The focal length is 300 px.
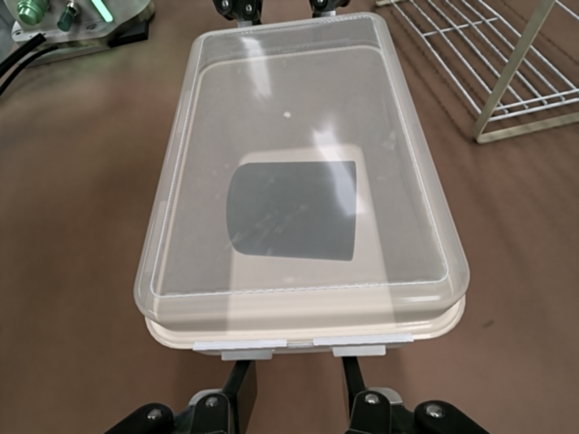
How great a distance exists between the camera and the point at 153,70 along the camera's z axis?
438mm

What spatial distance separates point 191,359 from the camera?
0.23 metres

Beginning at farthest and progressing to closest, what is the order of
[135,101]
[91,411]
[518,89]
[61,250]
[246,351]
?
[135,101]
[518,89]
[61,250]
[91,411]
[246,351]

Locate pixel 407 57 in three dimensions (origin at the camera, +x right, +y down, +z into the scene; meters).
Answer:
(0.153, -0.207, 0.393)

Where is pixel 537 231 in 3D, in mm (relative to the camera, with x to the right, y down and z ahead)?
(211, 13, 257)

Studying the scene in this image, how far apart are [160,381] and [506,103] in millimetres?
434

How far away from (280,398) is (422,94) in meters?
0.35

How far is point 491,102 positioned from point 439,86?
0.10m

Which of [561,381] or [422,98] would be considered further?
[422,98]

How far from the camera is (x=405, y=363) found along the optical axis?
0.717 ft

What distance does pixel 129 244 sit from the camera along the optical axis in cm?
29.4

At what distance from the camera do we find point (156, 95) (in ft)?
1.34

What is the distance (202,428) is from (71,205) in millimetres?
322

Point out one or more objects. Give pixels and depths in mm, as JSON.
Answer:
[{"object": "plastic storage box", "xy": [328, 196], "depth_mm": 135}]

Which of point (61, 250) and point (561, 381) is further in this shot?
point (61, 250)

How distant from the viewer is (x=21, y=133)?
0.40 metres

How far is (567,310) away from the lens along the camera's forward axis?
22.4 centimetres

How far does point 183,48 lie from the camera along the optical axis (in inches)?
18.09
